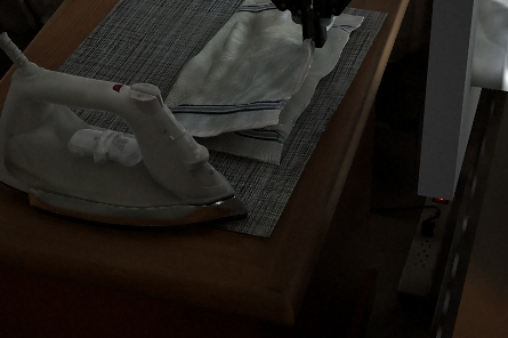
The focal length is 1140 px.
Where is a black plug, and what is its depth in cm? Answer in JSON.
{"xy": [429, 228], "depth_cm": 193.5}
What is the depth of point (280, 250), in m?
1.054
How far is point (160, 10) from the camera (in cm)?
142.9
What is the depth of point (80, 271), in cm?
105.9
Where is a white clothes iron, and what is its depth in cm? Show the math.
Pixel: (31, 144)
Edge pixels: (1, 115), (241, 201)
Size in pixels = √((241 − 1)² + (201 − 115)²) = 255 px
Actual size ≈ 24.4 cm
Depth = focal length × actual size ÷ size in pixels = 1140 × 24.4 ÷ 255 = 109.1 cm
